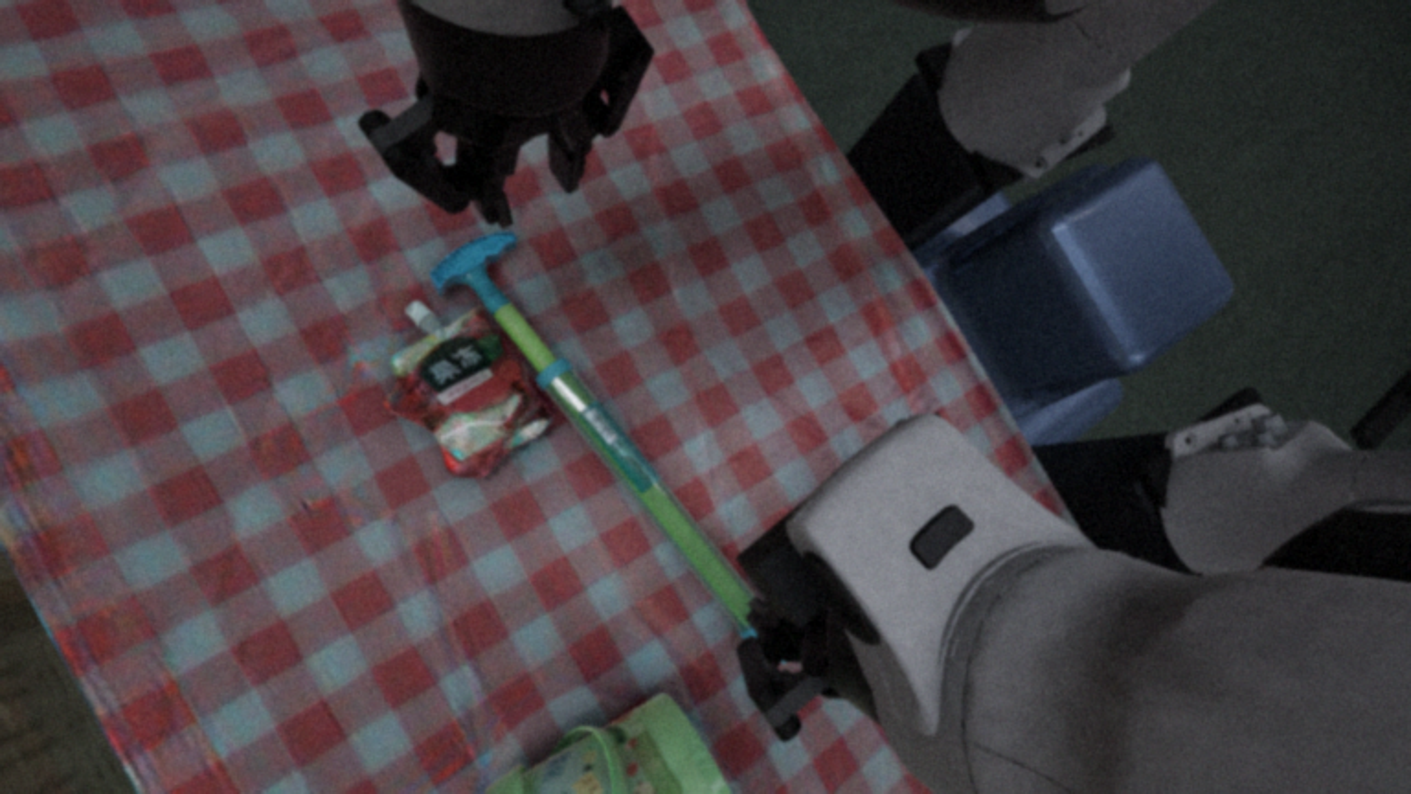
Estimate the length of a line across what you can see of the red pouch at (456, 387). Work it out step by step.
Actual size: about 11.0 cm
Endpoints: (420, 340), (507, 453)
Size in the image = sqrt((507 - 420)^2 + (453 - 340)^2) = 143 px
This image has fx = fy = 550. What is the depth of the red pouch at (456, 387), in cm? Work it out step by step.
Distance = focal length * actual size / size in the image = 550 * 11.0 / 143 = 42.3 cm
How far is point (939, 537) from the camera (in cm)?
16.3
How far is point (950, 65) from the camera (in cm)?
59.4
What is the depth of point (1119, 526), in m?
0.62
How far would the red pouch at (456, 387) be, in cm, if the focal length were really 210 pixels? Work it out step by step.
Distance = focal length * actual size / size in the image = 210 * 11.0 / 143 = 16.2 cm
